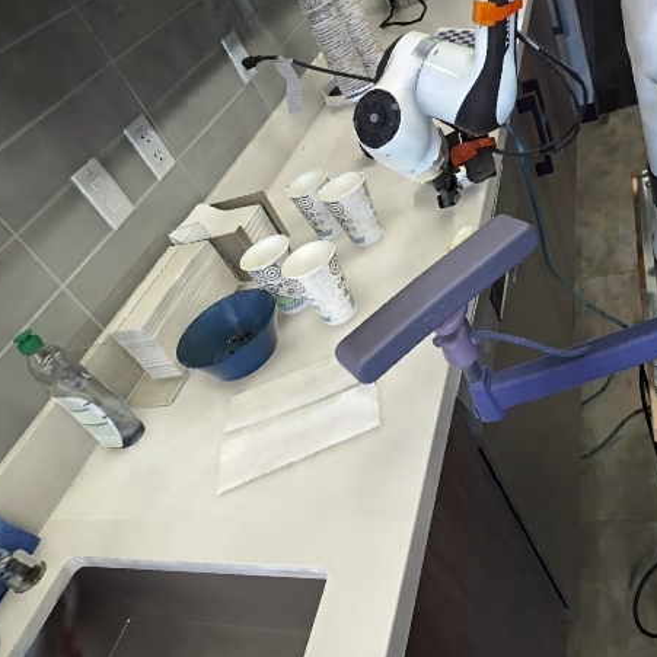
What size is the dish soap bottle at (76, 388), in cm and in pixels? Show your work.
True size: about 20.1 cm
Opposite edges: (34, 349), (135, 443)
Apparent size = sqrt((135 - 34)^2 + (443 - 349)^2) = 138 px
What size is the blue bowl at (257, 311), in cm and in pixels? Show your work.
True size: about 16.6 cm
Opposite edges: (181, 364), (276, 316)
Apparent size = sqrt((276 - 181)^2 + (364 - 316)^2) = 106 px
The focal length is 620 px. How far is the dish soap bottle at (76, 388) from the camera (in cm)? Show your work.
Distance from the camera = focal length * true size / apparent size = 620 * 20.1 / 138 = 90.3 cm
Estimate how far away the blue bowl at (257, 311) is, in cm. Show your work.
Distance from the camera = focal length * true size / apparent size = 620 * 16.6 / 106 = 97.1 cm
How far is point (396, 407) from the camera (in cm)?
79.3
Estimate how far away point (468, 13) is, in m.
1.964
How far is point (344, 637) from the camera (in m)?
0.592
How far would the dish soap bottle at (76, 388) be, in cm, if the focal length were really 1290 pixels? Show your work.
Distance from the camera = focal length * true size / apparent size = 1290 * 20.1 / 138 = 187.9 cm
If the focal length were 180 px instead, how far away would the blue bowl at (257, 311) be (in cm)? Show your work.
Distance from the camera = focal length * true size / apparent size = 180 * 16.6 / 106 = 28.2 cm
